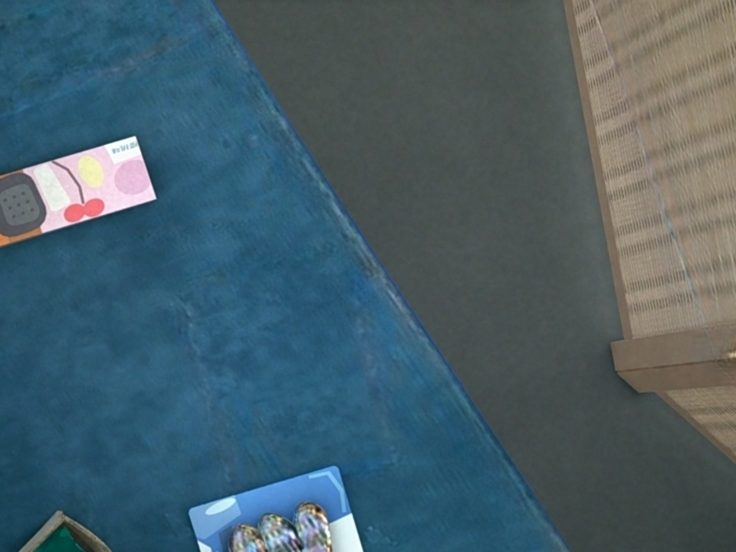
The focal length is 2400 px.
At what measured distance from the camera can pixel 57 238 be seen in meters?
1.875

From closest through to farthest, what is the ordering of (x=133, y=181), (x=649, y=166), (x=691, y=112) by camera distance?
(x=133, y=181) → (x=691, y=112) → (x=649, y=166)

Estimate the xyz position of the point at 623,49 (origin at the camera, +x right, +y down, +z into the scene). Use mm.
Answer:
(264, -234, 2478)

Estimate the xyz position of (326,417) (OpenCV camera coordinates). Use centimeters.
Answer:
(-3.2, 11.2, 189.8)

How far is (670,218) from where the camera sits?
2419 millimetres

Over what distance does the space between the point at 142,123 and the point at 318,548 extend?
36.0 cm

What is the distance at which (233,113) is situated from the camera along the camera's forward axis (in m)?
1.901

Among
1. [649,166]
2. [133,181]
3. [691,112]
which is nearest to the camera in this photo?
[133,181]

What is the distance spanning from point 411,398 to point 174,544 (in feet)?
0.721

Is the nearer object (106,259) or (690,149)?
(106,259)

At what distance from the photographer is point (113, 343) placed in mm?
1877

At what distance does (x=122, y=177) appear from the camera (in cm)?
183.7

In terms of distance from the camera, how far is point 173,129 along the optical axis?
1.893 metres

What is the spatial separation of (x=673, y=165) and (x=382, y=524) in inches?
25.15

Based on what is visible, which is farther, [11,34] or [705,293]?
[705,293]

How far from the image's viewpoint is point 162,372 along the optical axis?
6.173 ft

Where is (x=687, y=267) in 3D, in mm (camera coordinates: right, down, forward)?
(318, -8, 2391)

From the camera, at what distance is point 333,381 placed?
1901 millimetres

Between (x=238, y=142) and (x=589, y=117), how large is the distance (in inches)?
32.40

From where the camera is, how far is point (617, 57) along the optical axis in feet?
8.213

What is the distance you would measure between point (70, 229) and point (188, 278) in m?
0.100

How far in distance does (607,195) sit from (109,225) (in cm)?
87.9

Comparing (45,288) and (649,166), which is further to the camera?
(649,166)
